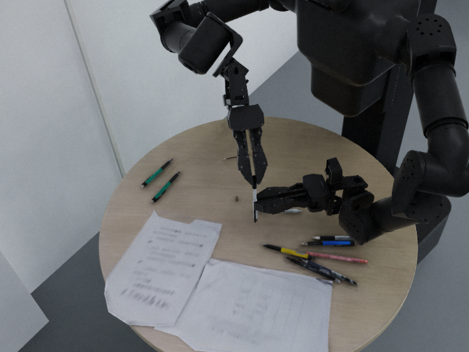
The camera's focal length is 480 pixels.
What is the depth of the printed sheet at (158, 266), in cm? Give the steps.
Real size ≈ 30.5 cm
Endpoints: (127, 324), (182, 223)
Apparent size = √((182 - 127)² + (324 - 223)²) = 115 px
Depth = focal length · real size / apparent size = 480 · 30.5 / 115 = 127.3 cm
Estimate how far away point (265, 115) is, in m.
2.796
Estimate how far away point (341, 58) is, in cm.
120.7
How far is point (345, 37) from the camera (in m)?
1.153
